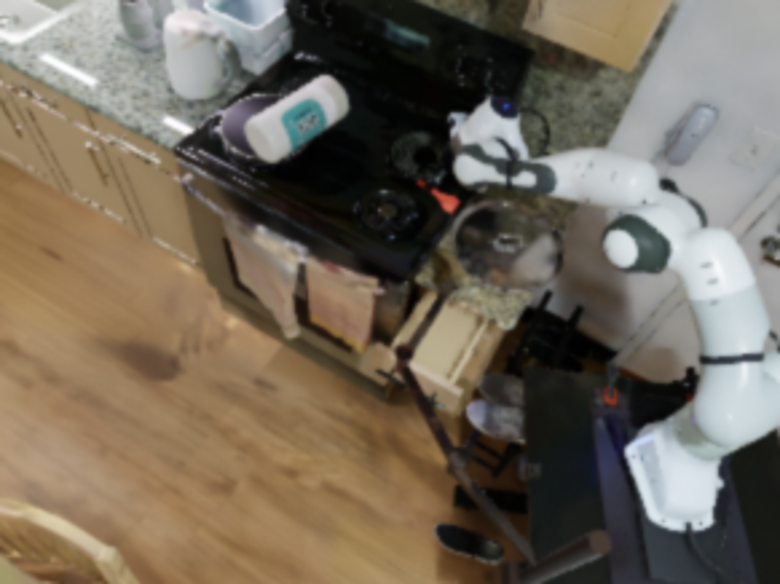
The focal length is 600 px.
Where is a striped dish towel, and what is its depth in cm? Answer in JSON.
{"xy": [272, 253], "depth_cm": 157.8}
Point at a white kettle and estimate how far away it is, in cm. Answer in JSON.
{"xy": [194, 30], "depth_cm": 169.6}
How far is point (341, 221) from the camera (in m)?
1.566
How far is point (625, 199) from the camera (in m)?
1.071
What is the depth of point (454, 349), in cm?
159.0
